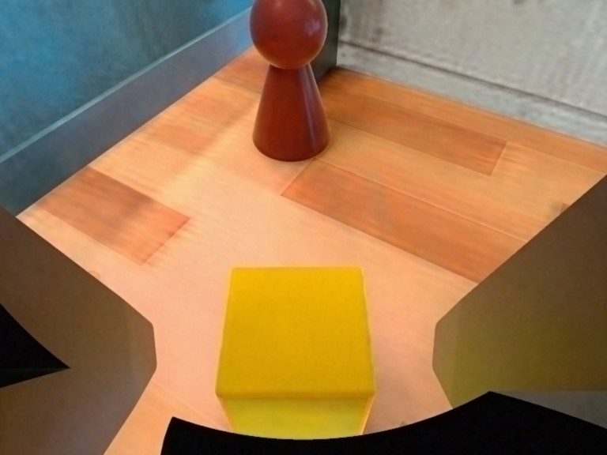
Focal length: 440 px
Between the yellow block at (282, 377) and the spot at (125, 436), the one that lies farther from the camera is the spot at (125, 436).
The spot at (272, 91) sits 7 in from the camera.
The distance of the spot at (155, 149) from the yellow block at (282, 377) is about 6 in.
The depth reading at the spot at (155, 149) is 8 in.
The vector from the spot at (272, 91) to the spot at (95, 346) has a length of 6 in.
